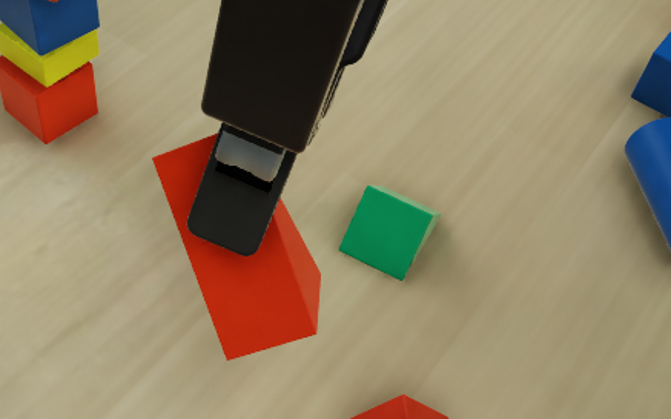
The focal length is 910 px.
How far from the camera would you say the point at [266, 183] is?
25.4 cm
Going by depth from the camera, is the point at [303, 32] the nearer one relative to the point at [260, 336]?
Yes
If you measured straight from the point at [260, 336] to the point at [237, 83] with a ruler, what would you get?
8.8 cm
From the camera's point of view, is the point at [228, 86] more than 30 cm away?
No
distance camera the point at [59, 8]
34.9 cm
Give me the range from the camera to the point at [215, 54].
20.0 cm
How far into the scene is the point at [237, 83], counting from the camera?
20.5 cm
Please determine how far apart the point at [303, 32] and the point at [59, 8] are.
19.4 cm
